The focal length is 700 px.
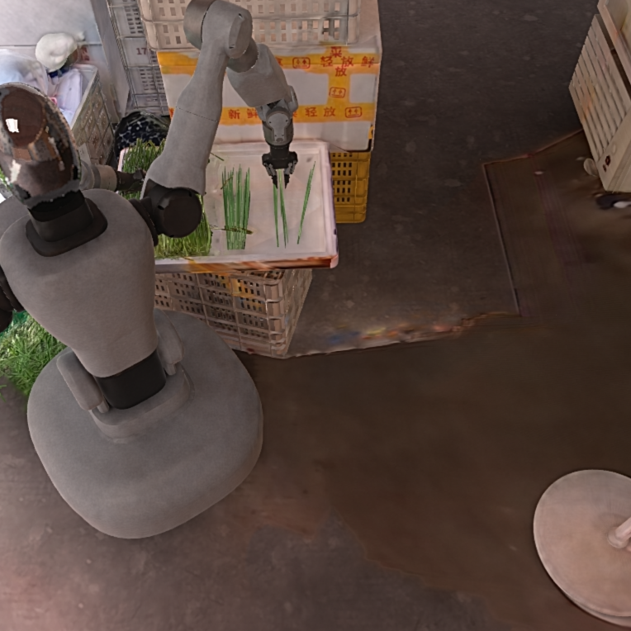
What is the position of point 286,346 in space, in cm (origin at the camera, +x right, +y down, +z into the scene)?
(-9.0, 9.5, 212.8)

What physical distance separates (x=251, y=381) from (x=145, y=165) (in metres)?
0.72

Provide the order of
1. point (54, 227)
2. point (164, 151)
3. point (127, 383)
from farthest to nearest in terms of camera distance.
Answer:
point (127, 383), point (164, 151), point (54, 227)

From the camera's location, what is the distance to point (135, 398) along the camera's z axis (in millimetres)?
1643

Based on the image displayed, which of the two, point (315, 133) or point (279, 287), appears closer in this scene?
point (279, 287)

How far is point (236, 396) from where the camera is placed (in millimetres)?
1774

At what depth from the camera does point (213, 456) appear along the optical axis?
5.523ft

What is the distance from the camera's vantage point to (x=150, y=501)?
64.06 inches

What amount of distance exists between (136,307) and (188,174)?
0.914 ft

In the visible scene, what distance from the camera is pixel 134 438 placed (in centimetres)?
168.9

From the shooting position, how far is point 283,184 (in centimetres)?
202.2

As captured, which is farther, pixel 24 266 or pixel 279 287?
pixel 279 287

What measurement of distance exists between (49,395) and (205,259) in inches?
20.79

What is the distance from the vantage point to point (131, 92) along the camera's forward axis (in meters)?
2.70

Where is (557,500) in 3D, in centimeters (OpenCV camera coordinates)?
(63.6, 48.7, 182.8)

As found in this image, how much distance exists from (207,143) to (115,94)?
151.4 centimetres

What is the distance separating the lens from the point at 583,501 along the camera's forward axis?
181.6 cm
